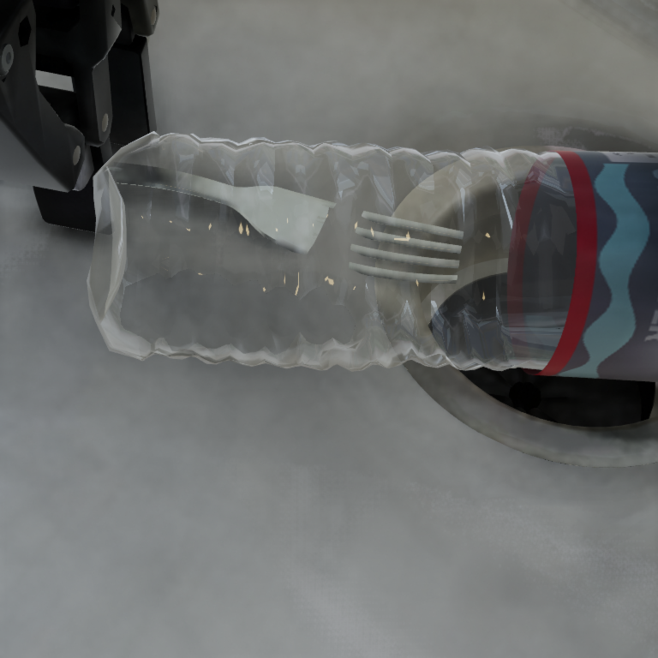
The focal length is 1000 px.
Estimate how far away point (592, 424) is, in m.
0.334
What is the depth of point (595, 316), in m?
0.231
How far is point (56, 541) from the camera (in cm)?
23.2
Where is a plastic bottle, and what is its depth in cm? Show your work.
Pixel: (493, 290)
Opposite edges: (370, 365), (380, 146)
Apparent size = sqrt((380 - 370)^2 + (365 - 146)^2) = 219 px
True size ≈ 5.2 cm
Depth = focal length * true size / apparent size = 1000 * 5.2 / 219 = 23.7 cm
